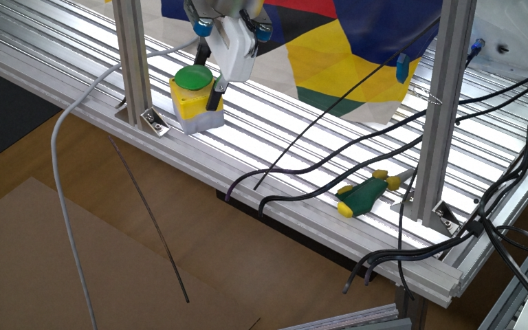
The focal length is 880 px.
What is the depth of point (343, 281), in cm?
211.9
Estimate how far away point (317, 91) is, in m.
1.470
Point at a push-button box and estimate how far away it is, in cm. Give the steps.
Pixel: (194, 80)
Endpoints: (188, 65), (205, 130)
Span in the image = √((205 - 188)² + (130 - 65)²) = 67 px
Real span ≈ 10.8 cm
Distance from the camera = focal length · real span / span in the image = 880 · 10.8 / 67 = 141.9 cm
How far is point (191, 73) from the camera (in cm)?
136.5
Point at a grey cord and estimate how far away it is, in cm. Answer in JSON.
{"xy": [84, 285], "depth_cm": 173.4}
